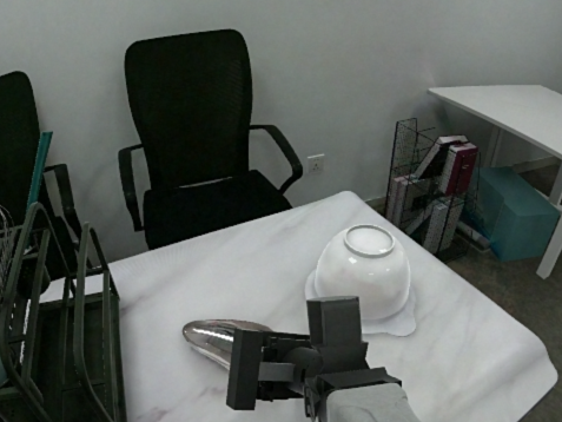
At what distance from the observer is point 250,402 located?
41.7cm

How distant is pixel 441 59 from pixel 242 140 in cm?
121.3

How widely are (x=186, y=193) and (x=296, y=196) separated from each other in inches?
25.07

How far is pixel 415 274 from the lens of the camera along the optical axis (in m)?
0.825

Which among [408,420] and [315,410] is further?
[315,410]

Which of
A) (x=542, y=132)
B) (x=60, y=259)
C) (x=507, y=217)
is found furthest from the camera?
(x=507, y=217)

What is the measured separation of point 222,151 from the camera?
1.579 m

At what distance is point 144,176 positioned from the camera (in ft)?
5.414

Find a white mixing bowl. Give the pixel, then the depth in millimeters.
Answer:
(389, 296), 678 millimeters

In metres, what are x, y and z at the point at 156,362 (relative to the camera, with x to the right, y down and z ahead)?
(-0.211, 0.249, 0.635)

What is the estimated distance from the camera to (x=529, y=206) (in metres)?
1.876

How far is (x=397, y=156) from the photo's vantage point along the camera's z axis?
2219 millimetres

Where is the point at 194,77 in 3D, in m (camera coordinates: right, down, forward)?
(-0.315, -0.493, 1.442)

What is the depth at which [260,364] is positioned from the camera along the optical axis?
0.432 meters

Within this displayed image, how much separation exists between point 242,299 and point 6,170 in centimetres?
104.2

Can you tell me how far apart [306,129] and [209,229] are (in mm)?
749

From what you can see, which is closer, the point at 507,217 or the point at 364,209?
the point at 364,209

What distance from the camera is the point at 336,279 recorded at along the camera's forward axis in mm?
692

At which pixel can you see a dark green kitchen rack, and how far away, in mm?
[94,397], 404 mm
